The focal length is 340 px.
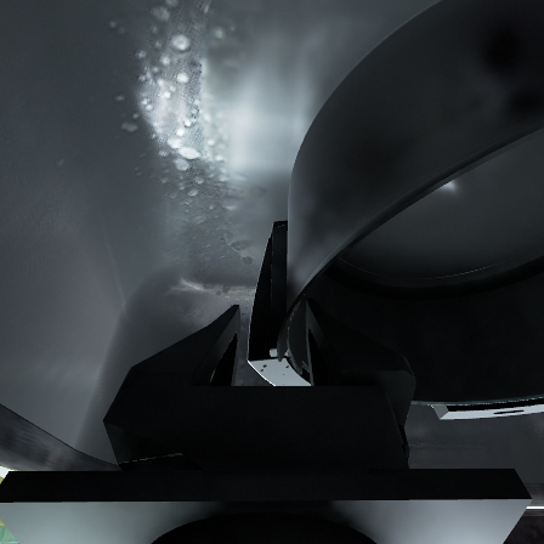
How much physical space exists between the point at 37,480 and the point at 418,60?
154 mm

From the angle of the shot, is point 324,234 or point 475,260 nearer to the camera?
point 324,234

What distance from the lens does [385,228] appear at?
24.0 centimetres

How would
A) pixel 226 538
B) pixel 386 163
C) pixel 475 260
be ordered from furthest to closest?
pixel 475 260, pixel 386 163, pixel 226 538

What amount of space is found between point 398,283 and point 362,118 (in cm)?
19.3

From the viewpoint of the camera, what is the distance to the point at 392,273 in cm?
28.0

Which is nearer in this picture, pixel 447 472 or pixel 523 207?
pixel 447 472

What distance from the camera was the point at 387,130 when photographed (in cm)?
10.6

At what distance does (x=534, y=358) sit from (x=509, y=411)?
4.1 cm

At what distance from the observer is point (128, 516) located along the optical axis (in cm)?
6.8

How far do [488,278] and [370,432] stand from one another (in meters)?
0.253

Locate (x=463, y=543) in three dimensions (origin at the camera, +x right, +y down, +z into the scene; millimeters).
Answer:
(41, 58, 73)

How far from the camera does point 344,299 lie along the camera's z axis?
262 millimetres

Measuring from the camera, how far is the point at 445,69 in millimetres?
101

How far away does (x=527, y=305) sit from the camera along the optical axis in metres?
0.252

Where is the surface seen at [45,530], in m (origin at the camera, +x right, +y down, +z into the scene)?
(-0.045, 0.052, 0.071)

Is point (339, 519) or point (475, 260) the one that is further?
point (475, 260)

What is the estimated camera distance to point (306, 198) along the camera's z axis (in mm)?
142

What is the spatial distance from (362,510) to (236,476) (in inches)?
0.99

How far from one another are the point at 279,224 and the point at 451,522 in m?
0.184

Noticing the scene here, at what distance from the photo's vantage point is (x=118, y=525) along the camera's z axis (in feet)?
0.229

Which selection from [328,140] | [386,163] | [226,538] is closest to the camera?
[226,538]

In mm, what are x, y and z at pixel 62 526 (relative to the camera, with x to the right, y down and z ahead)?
(-42, 51, 70)
